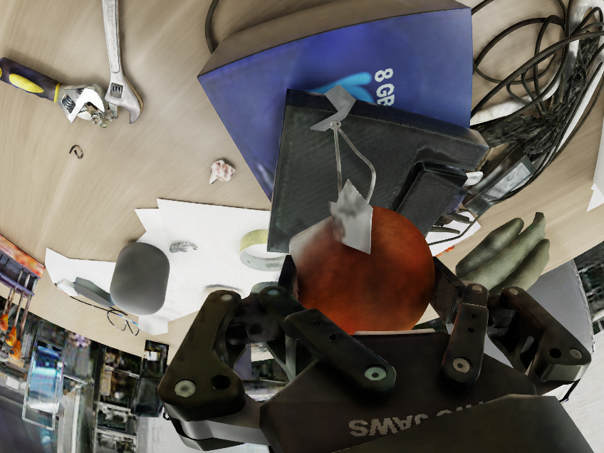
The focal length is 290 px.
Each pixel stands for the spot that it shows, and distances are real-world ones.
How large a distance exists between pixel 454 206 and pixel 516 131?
0.402 ft

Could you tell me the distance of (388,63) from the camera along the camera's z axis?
0.150 m

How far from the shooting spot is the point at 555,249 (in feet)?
1.734

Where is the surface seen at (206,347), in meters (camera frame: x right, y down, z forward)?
(-0.029, 0.037, 0.082)

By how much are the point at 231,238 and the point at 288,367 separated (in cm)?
34.6

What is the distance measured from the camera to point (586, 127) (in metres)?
0.253

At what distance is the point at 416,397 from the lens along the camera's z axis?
0.213 feet

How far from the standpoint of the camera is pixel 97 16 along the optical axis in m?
0.166

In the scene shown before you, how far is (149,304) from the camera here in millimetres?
394

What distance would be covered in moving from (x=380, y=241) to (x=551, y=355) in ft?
0.275

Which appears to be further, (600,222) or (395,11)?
(600,222)

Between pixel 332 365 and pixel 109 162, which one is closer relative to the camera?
pixel 332 365

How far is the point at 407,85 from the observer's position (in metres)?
0.161

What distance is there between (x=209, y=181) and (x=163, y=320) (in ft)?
1.951

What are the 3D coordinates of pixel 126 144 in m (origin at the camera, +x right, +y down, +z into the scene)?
(-0.202, -0.091, 0.285)

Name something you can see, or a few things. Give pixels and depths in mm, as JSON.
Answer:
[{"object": "yellow tape roll", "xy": [255, 265], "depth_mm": 461}, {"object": "blue box", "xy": [242, 46], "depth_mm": 164}]

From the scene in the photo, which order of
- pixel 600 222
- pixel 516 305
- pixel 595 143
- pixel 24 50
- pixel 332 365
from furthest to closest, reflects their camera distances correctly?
pixel 600 222, pixel 595 143, pixel 24 50, pixel 516 305, pixel 332 365

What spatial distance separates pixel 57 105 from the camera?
0.753ft
